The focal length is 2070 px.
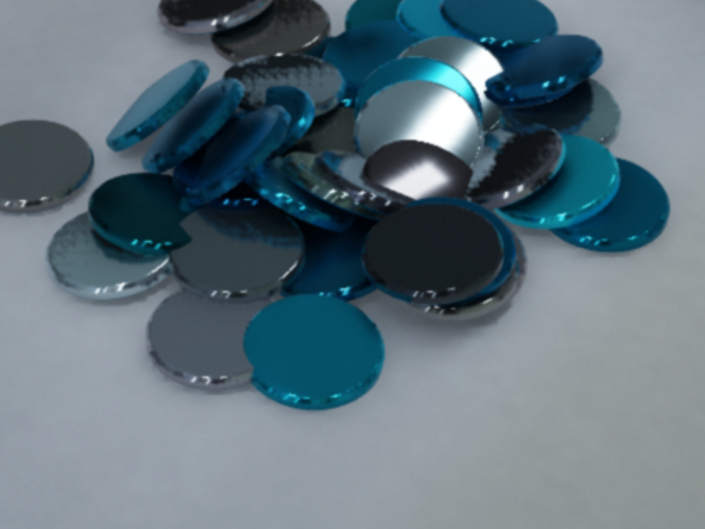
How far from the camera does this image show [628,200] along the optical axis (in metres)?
0.43

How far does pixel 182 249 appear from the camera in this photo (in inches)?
16.11

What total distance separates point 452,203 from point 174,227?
0.06 meters

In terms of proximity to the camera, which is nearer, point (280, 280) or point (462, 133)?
point (280, 280)

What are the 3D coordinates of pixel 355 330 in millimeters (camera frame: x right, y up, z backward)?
(1, -13, -397)

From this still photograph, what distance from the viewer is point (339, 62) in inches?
17.89

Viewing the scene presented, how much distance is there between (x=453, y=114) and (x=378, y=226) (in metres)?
0.04

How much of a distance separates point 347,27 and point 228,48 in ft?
0.09

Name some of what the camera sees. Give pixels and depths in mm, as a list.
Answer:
- mirror disc (312,356): 392 mm

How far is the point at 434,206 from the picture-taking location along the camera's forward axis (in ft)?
1.35

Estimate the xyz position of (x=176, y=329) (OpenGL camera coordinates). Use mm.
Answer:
(-34, -12, -396)

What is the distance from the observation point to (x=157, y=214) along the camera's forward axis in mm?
416

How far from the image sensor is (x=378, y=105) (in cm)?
43.8

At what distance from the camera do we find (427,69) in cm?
44.6

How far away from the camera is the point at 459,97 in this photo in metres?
0.44

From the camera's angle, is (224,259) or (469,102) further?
(469,102)

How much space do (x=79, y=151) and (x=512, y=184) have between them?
0.09 m

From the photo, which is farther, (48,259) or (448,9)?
(448,9)
